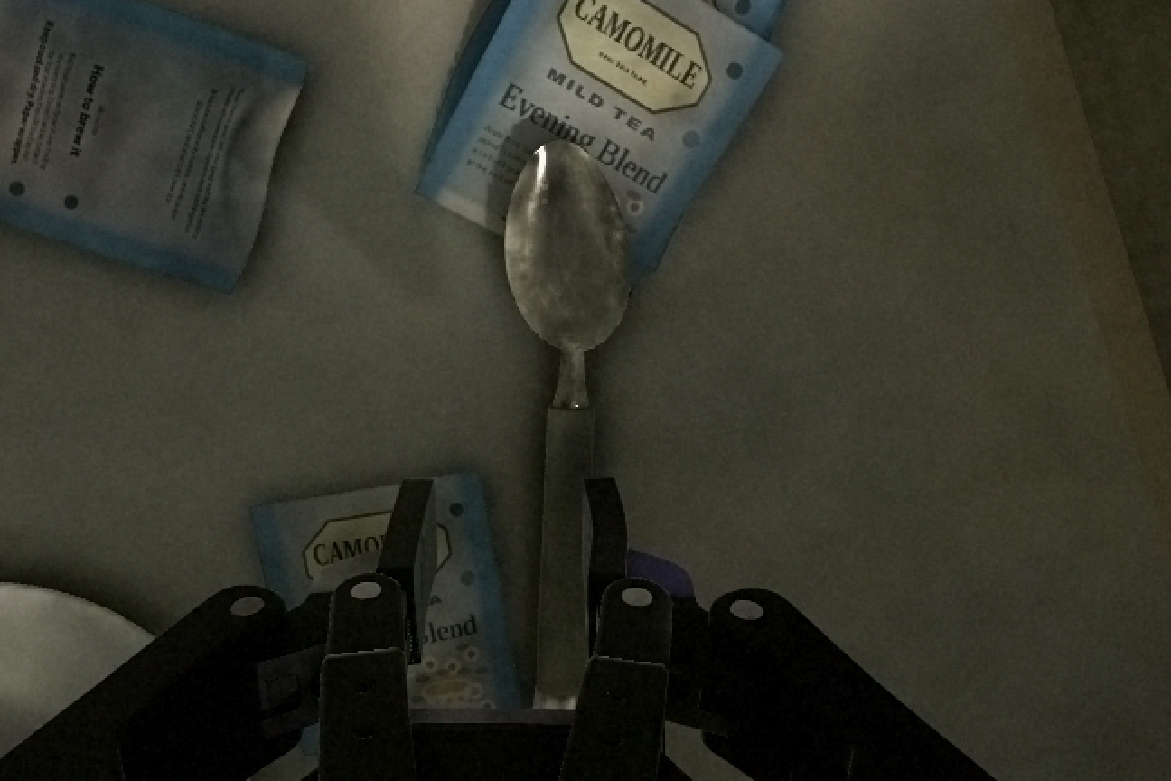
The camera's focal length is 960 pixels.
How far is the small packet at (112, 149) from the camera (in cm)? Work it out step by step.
Physical size ~ 6.6 cm
Edges: (82, 247), (159, 4)
Apparent size = sqrt((159 - 82)**2 + (247 - 4)**2) = 255 px
Depth = focal length * physical size / apparent size = 960 * 6.6 / 255 = 24.8 cm
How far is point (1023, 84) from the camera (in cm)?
25.0
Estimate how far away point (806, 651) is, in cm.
14.6
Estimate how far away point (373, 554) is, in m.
0.182
